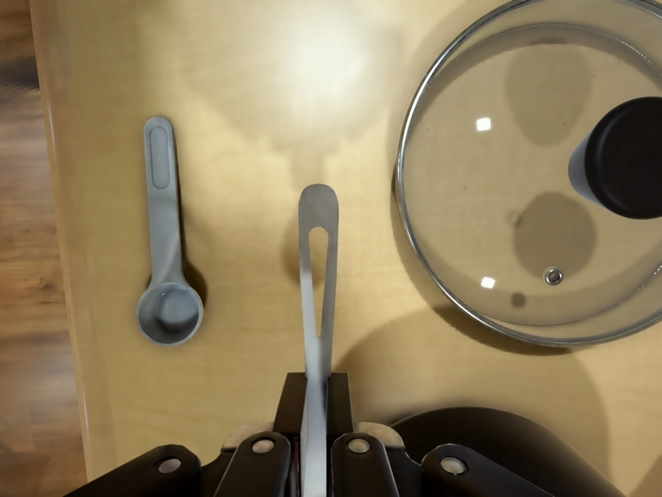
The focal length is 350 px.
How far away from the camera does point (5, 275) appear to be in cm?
102.6

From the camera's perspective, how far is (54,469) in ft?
3.493

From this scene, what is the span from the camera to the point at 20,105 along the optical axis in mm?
992

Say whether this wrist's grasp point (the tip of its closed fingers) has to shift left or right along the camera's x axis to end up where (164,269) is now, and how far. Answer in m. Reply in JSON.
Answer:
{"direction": "left", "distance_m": 0.103}

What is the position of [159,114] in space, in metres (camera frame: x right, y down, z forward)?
(-0.114, -0.089, 0.234)

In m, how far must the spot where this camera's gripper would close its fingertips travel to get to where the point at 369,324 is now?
0.126

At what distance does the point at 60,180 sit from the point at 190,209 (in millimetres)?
90

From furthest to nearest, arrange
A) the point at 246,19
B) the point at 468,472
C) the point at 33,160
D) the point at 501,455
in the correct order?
the point at 33,160 → the point at 246,19 → the point at 501,455 → the point at 468,472

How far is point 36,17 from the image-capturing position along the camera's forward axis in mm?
231

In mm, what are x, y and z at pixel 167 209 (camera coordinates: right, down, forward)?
(-106, -25, 229)

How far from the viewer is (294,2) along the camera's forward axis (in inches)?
9.02

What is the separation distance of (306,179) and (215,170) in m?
0.062

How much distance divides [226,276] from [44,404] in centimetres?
121.1

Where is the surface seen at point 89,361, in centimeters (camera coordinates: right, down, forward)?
(-16.9, 7.9, 24.6)

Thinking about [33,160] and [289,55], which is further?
[33,160]

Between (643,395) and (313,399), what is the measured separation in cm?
26.4

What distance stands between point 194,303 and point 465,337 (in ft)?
0.615

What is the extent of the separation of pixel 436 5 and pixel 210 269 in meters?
0.229

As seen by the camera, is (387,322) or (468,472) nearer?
(468,472)

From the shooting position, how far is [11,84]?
0.989m

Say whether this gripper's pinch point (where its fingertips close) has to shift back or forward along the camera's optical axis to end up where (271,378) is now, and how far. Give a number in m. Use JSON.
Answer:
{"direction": "forward", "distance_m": 0.125}

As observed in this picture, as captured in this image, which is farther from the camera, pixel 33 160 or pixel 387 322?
pixel 33 160

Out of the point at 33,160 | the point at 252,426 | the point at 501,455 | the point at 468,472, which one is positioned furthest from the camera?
the point at 33,160

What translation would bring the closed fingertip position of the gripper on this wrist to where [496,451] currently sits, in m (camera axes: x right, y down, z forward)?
(0.092, 0.056, 0.066)

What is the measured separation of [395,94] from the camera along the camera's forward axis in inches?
9.15

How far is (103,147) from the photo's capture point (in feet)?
0.775

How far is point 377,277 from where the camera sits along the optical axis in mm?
241
